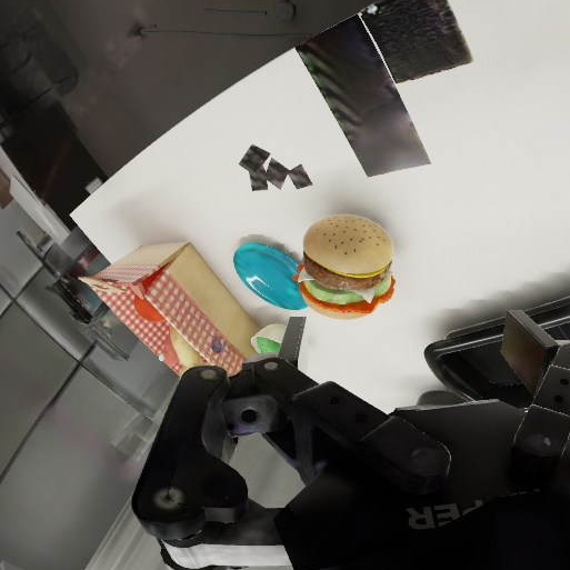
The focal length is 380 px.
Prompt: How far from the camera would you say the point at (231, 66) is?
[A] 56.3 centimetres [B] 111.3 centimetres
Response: [B] 111.3 centimetres

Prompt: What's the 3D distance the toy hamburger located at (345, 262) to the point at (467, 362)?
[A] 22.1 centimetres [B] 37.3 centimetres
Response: [A] 22.1 centimetres

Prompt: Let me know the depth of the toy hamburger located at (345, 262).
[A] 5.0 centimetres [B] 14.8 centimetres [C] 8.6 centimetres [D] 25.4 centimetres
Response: [D] 25.4 centimetres

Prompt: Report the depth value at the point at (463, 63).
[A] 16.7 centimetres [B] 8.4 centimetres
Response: [A] 16.7 centimetres

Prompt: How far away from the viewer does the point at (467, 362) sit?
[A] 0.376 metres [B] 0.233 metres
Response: [A] 0.376 metres

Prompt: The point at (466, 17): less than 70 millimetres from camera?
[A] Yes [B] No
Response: [B] No

